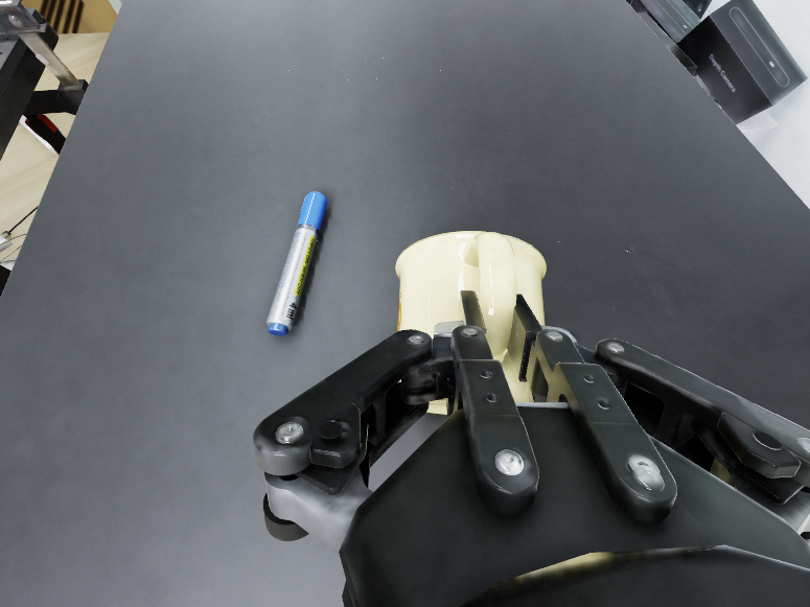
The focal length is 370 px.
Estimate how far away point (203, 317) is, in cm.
27.3
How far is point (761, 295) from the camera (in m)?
0.304
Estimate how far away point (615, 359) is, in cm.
11.4
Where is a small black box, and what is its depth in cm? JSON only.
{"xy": [753, 79], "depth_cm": 66.2}
